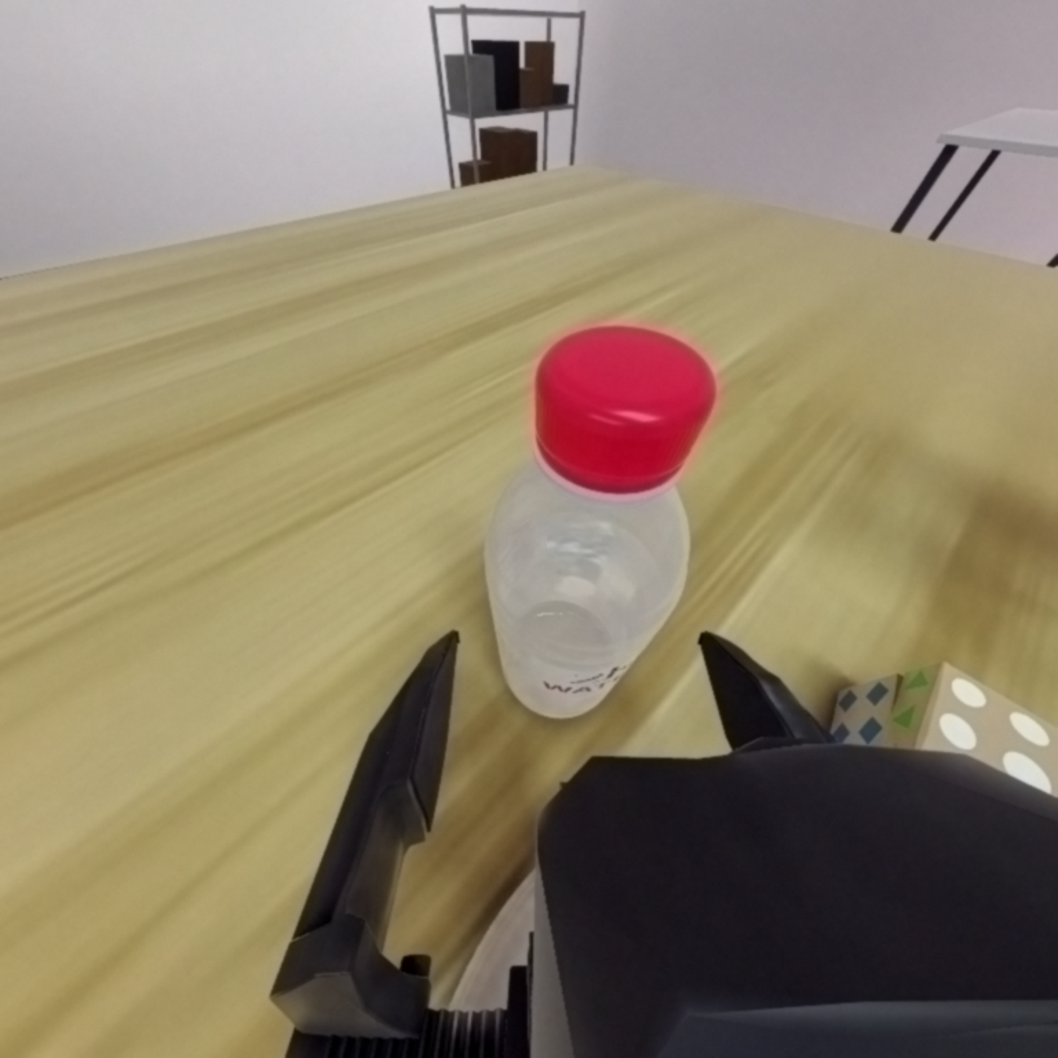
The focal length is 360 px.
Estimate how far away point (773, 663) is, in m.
0.197
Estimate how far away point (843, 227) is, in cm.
64.8
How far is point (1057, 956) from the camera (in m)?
0.014
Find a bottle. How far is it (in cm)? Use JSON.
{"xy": [550, 612], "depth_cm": 8.5}
